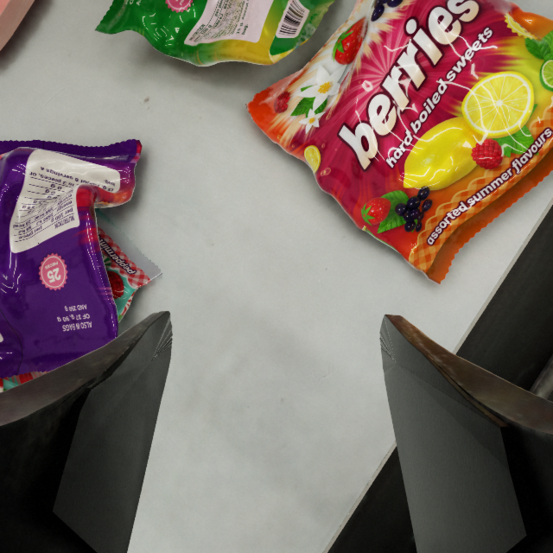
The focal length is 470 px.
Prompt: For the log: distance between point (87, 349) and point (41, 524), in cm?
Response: About 19.3 cm.

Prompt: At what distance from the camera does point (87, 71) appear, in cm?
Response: About 34.4 cm.

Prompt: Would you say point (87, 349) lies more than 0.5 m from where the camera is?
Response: No.

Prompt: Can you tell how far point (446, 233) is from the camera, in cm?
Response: About 22.7 cm.

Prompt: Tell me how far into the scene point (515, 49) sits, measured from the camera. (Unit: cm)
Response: About 20.8 cm.

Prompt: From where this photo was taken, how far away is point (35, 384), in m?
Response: About 0.088 m.

